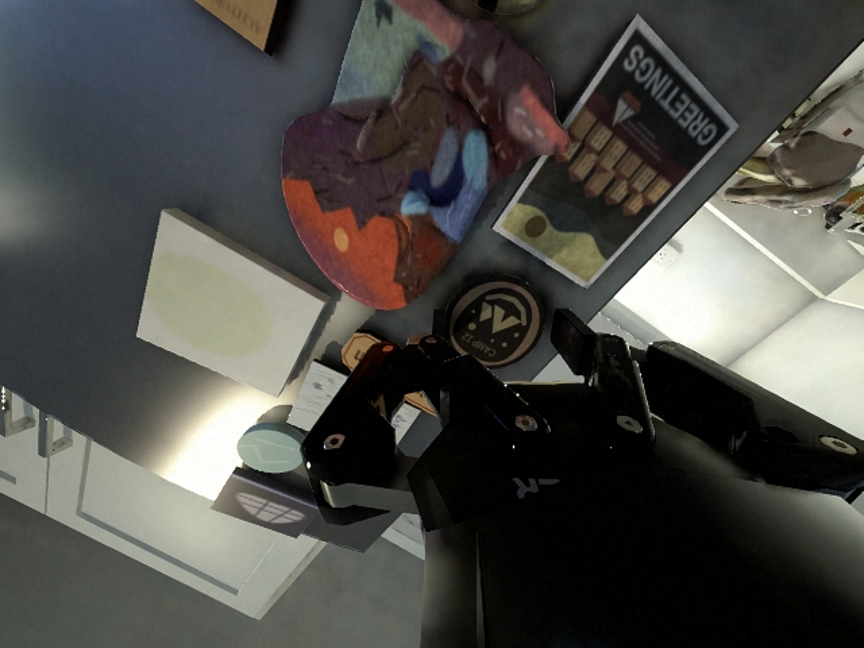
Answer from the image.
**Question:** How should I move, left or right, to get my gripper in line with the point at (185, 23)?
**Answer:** Left.

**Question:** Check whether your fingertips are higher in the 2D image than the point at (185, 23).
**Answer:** No.

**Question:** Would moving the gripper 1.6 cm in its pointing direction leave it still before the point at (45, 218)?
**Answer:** Yes.

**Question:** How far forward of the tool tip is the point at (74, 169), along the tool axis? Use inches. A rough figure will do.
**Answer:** 1 in.

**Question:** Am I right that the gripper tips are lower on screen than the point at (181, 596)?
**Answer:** No.

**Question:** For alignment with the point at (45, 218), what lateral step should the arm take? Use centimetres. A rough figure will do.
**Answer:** 28 cm to the left.

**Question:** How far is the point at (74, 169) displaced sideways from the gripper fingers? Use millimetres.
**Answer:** 245 mm to the left.

